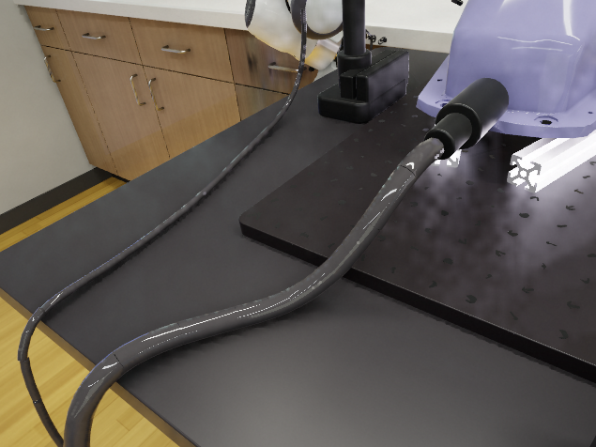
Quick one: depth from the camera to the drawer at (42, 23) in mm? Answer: Its depth is about 1848 mm.
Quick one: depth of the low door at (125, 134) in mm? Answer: Its depth is about 1899 mm.
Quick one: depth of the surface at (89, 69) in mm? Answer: Its depth is about 1808 mm.
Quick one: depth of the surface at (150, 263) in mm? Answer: Its depth is about 357 mm.
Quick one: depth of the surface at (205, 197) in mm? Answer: Its depth is about 429 mm.
